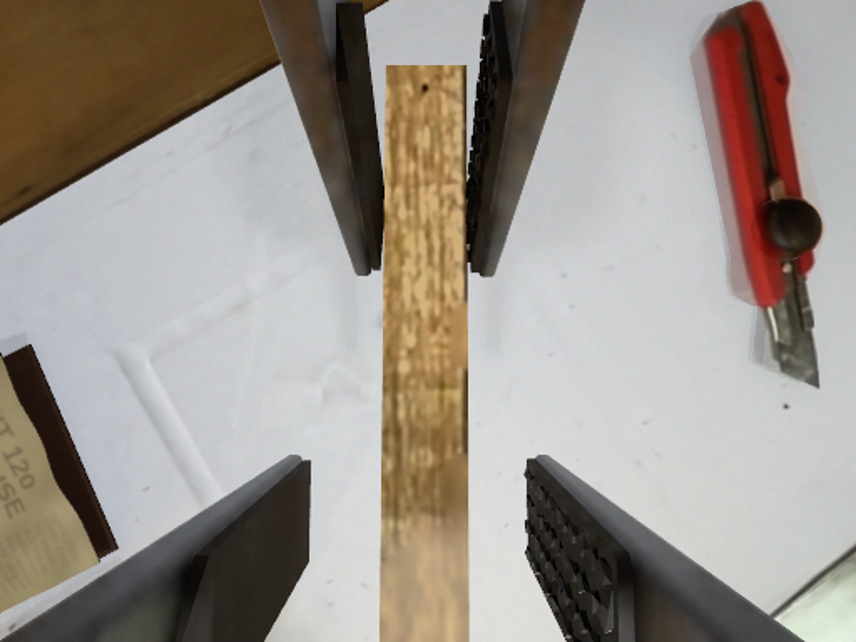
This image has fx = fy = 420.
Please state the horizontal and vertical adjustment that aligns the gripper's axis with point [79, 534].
left by 14.8 centimeters, down by 4.0 centimeters
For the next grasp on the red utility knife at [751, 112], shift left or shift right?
right
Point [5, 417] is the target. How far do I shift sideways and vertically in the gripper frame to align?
left by 18.0 centimeters, up by 1.0 centimeters
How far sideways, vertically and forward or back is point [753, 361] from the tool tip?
right by 15.0 centimeters, up by 3.4 centimeters, forward by 8.5 centimeters
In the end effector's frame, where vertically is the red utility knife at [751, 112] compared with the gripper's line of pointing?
up by 14.6 centimeters
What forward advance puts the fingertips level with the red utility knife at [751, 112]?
about 7.6 centimeters
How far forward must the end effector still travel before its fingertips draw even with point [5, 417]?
about 7.7 centimeters
